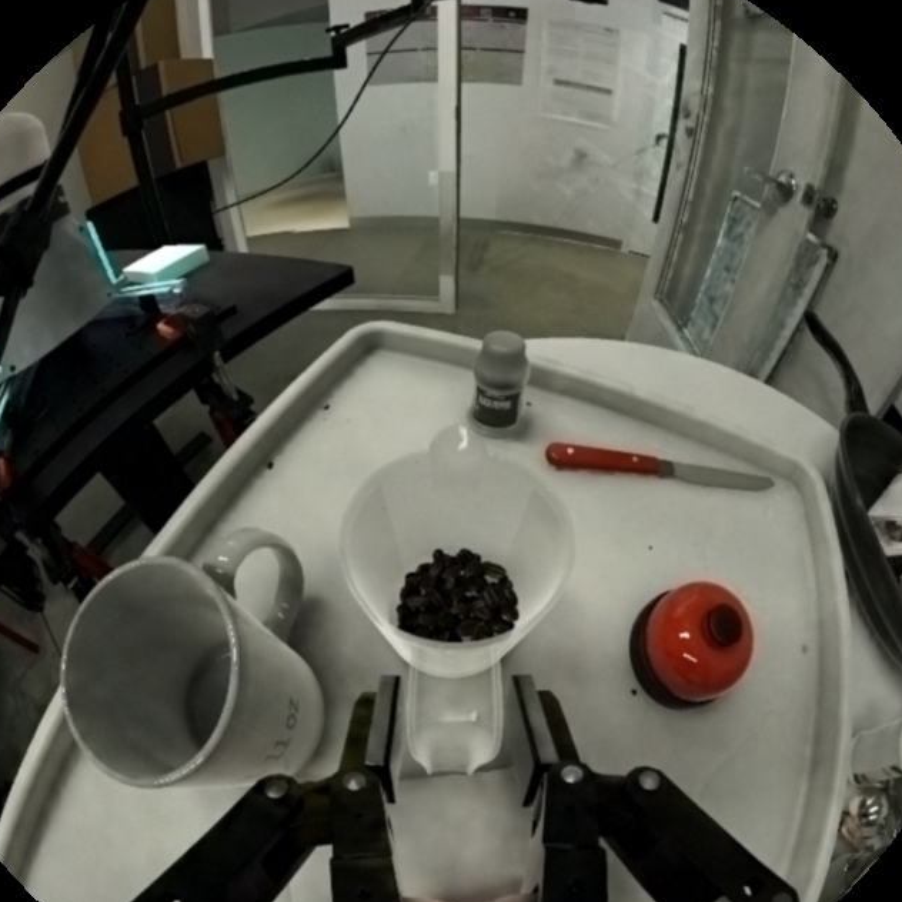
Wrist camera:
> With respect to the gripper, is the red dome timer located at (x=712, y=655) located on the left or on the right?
Right, no doubt.
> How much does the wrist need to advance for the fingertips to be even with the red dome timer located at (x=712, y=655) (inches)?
It's 0.9 inches.
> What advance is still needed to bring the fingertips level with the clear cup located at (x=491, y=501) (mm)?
71 millimetres in the pointing direction.
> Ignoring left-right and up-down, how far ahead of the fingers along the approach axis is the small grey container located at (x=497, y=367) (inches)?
6.1 inches ahead.
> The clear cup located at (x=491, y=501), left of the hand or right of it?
Right for the clear cup located at (x=491, y=501).
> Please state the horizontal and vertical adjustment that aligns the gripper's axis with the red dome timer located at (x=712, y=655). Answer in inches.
Move the gripper 4.9 inches to the right and 0.7 inches down.
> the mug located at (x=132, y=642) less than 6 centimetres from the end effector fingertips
no
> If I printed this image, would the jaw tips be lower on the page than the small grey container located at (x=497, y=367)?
Yes.
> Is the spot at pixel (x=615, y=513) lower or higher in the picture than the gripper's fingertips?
The spot at pixel (x=615, y=513) is higher in the picture.
